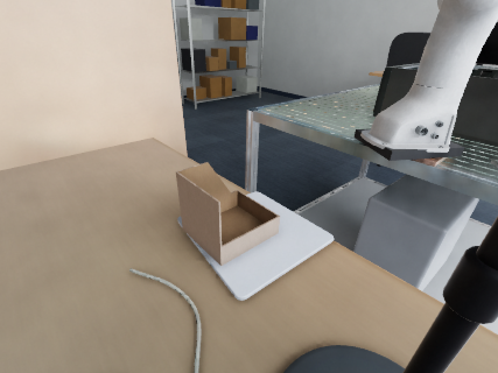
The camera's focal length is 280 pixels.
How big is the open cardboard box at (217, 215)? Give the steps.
Physical size: about 18.2 cm
Opposite edges: (177, 186), (257, 245)
Size in pixels = sqrt((257 - 177)^2 + (245 - 186)^2) = 99 px
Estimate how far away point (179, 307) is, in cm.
41.3
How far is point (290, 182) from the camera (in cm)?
235.8
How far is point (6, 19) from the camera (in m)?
0.681
